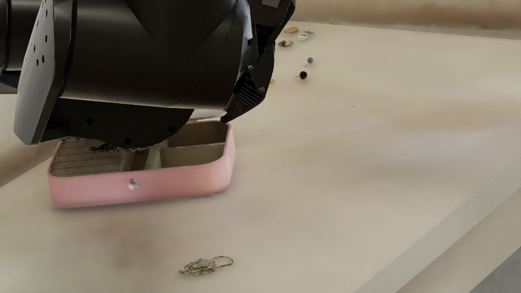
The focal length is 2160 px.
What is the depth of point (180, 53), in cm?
126.6
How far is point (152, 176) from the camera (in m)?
1.865
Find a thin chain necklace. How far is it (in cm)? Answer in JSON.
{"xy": [198, 264], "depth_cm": 172.4}
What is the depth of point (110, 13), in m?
1.260
